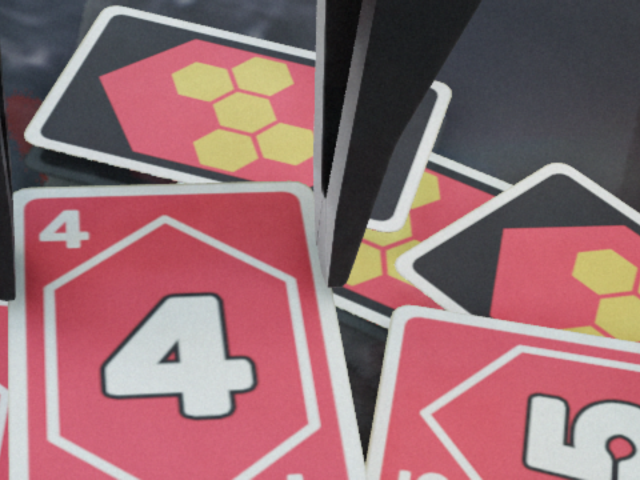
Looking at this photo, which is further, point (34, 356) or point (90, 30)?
point (90, 30)

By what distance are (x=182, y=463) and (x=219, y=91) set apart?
5.95 inches

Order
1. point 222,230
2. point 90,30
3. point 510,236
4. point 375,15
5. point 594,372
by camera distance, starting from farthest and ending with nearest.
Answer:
1. point 90,30
2. point 510,236
3. point 594,372
4. point 222,230
5. point 375,15

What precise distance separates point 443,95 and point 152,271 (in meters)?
0.13

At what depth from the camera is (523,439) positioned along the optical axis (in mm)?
351

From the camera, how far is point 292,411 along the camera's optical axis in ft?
0.99

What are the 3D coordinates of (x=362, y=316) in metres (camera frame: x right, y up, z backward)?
(0.009, -0.016, -0.380)

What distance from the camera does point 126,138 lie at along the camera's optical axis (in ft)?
1.35

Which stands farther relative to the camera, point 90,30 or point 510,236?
point 90,30

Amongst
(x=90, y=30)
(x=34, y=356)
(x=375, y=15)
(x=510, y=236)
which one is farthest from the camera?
(x=90, y=30)

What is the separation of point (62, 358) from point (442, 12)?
8.6 cm

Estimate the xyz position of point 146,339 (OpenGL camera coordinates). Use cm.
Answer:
(-2.9, -1.7, -31.3)

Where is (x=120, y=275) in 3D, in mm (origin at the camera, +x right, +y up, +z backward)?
(-35, -6, -324)

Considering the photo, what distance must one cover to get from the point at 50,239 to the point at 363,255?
8.6 centimetres

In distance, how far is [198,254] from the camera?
329 mm

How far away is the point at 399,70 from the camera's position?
28.9cm

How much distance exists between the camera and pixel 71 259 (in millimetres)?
326

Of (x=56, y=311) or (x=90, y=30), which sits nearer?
(x=56, y=311)

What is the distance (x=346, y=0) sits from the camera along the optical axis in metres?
0.32

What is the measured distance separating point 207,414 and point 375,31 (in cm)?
6.9

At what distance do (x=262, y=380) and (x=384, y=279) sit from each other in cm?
8.6

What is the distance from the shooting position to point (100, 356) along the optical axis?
0.31 metres

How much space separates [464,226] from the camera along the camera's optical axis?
1.314 feet
